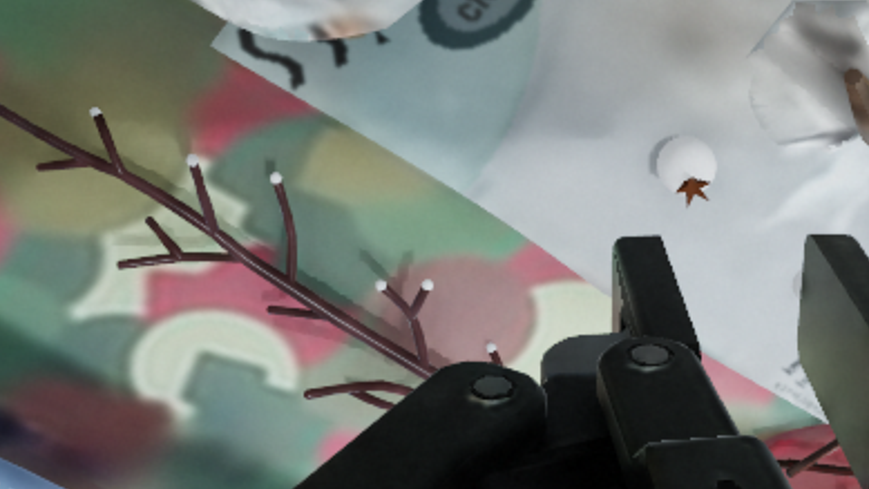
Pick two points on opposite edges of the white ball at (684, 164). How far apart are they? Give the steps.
Actual span ≈ 1.3 cm
Endpoints: (665, 145), (707, 187)
Span in the image = √((707 − 665)² + (187 − 145)²) = 59 px
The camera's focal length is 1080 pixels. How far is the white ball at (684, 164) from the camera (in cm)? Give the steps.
Distance = focal length × actual span ÷ span in the image = 1080 × 1.3 ÷ 59 = 23.8 cm
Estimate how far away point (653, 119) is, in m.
0.23
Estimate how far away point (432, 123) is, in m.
0.23
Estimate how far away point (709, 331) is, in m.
0.25
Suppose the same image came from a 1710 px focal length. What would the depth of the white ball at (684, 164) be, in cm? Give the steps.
Distance = focal length × actual span ÷ span in the image = 1710 × 1.3 ÷ 59 = 37.7 cm
